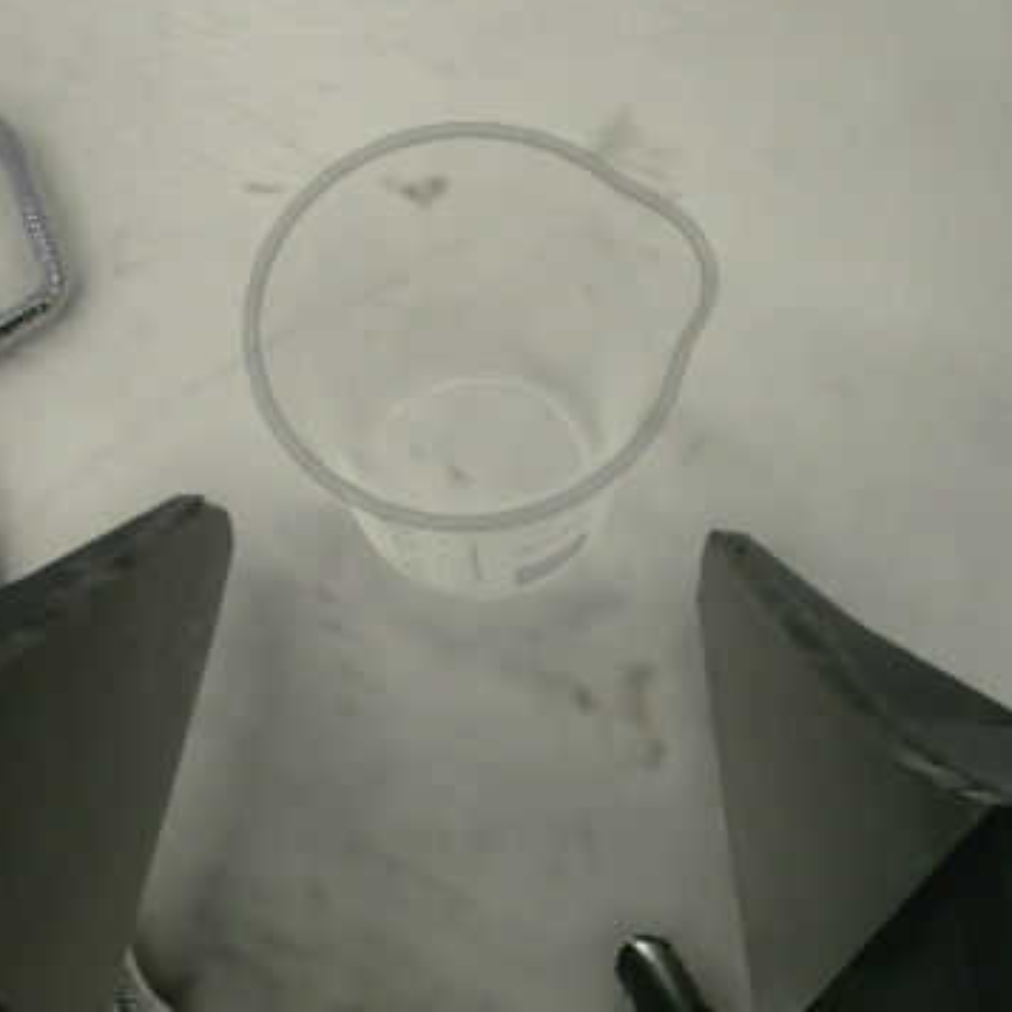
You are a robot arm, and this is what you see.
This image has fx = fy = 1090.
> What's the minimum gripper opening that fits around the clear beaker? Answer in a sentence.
I'd estimate 4.8 cm.
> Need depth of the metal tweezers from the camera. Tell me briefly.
Depth: 15.0 cm.
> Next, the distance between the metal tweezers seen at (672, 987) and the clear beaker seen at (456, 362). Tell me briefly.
roughly 9.9 cm
